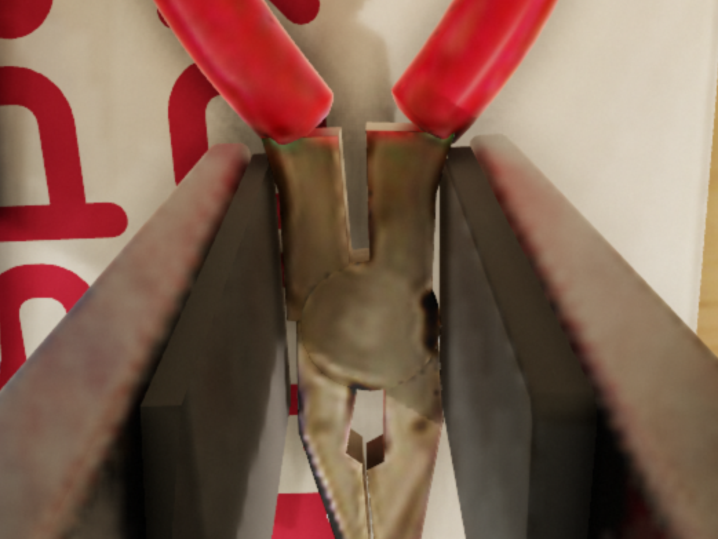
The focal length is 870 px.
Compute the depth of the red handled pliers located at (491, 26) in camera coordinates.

About 7.9 centimeters.

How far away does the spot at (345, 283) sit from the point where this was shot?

8.7 centimeters or so.

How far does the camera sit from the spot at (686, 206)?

10.6 centimeters or so.

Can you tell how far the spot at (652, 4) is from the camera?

Maybe 10.0 centimeters.

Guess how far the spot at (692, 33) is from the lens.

Somewhere near 10.0 centimeters.

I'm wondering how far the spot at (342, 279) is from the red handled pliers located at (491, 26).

approx 2.7 centimeters

